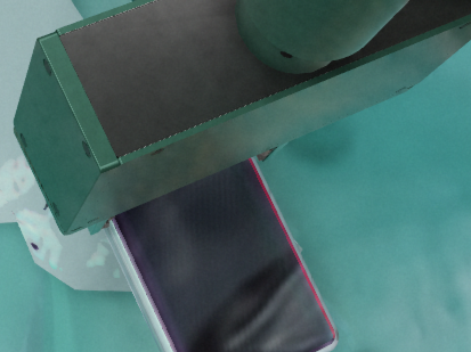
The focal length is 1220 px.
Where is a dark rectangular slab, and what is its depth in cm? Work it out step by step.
Position in the image: (246, 275)
Edges: (146, 320), (298, 249)
Size in pixels = sqrt((298 - 146)^2 + (320 - 249)^2) = 168 px
True size ≈ 7.6 cm
Depth = focal length * true size / size in pixels = 1220 * 7.6 / 168 = 55.2 cm
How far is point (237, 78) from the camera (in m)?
0.36
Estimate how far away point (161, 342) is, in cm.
51.3
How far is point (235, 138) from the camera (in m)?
0.39
